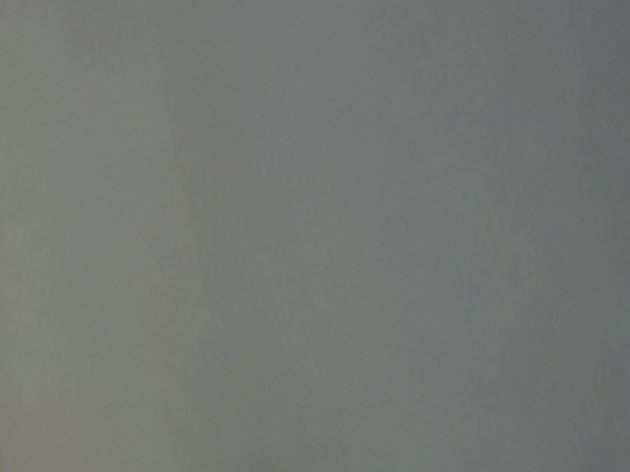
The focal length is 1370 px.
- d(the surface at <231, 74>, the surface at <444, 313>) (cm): 3.7
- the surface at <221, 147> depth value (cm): 14.9
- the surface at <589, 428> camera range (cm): 11.5
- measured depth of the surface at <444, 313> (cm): 12.6
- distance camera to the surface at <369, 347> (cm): 13.6
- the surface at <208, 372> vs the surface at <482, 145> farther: surface at <208, 372>
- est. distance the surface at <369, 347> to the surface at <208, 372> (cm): 3.1
